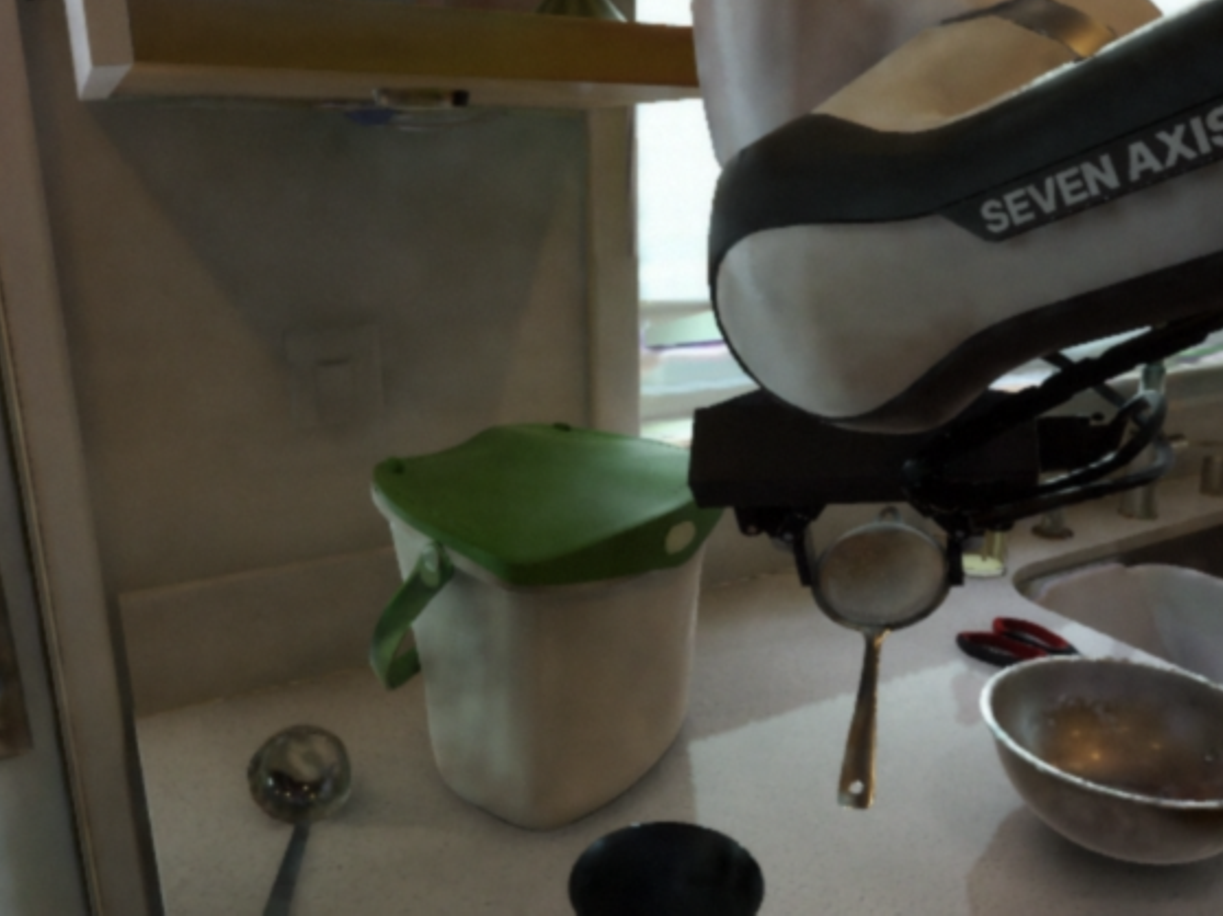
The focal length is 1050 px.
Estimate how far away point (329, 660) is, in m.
0.943
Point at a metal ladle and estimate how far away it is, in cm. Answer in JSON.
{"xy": [303, 759], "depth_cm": 75.3}
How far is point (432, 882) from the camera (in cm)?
67.0
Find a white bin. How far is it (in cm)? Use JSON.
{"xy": [566, 636], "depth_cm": 66.5}
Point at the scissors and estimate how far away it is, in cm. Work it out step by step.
Position in the image: (1004, 643)
Edges: (960, 650), (1056, 633)
Apparent size = sqrt((1056 - 960)**2 + (650 - 633)**2) = 97 px
True size ~ 9.7 cm
Depth = focal length * true size / apparent size = 1050 * 9.7 / 97 = 105.0 cm
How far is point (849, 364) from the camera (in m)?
0.288
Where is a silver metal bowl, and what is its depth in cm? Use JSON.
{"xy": [1143, 770], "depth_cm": 77.2}
